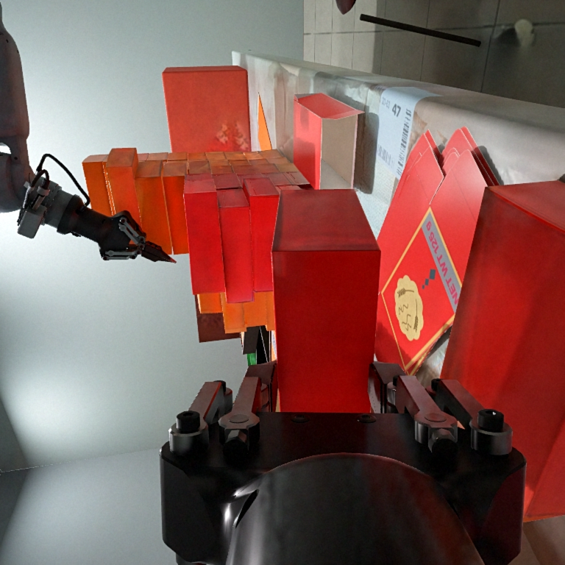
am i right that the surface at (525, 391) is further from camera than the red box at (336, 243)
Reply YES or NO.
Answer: YES
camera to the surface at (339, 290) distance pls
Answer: I'd say 7.4 inches.
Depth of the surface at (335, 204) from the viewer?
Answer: Depth: 9.4 inches.
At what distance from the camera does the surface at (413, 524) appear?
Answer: Around 2.8 inches.
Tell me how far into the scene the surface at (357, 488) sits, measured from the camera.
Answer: Estimated at 3.1 inches.
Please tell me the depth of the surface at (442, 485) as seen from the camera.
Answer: Approximately 3.8 inches.
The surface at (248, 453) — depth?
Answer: 4.6 inches, roughly.
